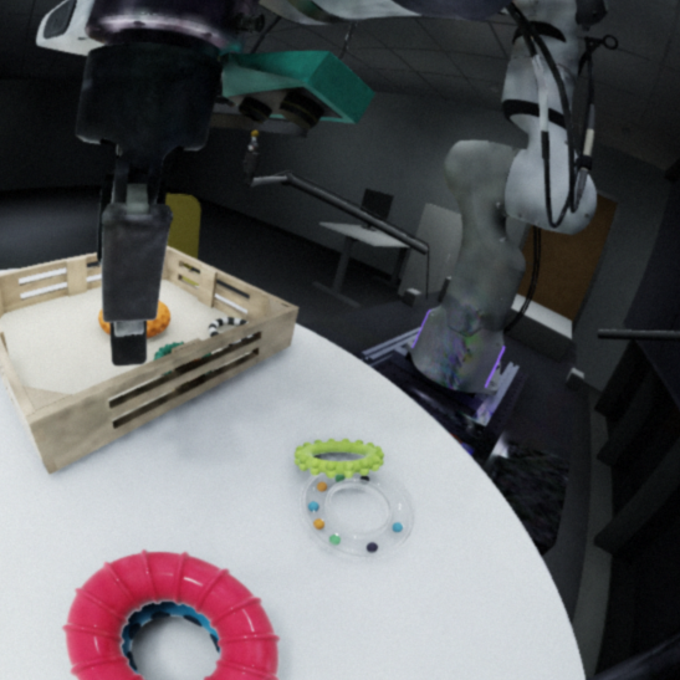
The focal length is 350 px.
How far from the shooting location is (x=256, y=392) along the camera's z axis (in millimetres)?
334

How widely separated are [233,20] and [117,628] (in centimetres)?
27.1

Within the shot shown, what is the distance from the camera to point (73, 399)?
0.602 ft

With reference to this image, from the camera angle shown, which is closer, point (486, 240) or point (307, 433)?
point (307, 433)

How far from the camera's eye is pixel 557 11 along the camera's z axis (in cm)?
25.6

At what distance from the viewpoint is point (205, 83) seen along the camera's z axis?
4.92 inches

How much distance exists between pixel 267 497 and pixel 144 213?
0.200 meters

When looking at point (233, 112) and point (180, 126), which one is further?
point (233, 112)

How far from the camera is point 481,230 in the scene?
1.534 feet

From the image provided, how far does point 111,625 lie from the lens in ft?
0.290

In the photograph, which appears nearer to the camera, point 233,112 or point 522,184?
point 522,184

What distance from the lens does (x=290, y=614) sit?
0.520ft

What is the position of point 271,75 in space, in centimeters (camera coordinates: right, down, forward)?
(-3.2, -12.7, 13.3)

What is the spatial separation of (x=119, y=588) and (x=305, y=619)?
10.7 centimetres

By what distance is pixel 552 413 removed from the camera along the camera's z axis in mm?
670

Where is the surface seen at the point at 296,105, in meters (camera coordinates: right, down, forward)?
(-0.021, -0.115, 0.145)
